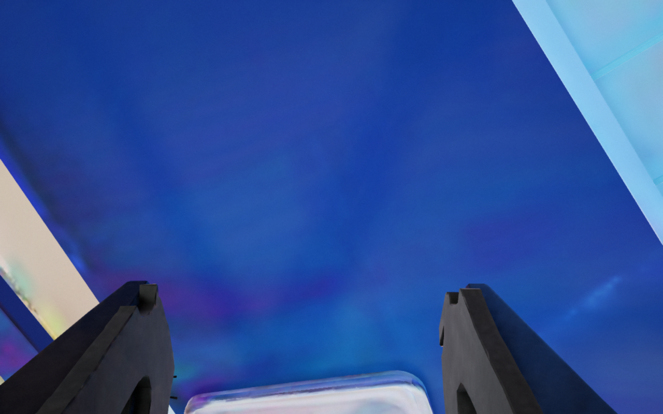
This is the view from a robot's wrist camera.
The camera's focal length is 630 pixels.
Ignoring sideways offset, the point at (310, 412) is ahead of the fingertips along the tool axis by 12.3 cm.
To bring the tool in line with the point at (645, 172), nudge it right.
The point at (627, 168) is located 7.2 cm from the end effector's fingertips.
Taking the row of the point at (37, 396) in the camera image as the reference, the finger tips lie above it.
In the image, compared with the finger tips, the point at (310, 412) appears lower.
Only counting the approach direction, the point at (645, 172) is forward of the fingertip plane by 3.9 cm.
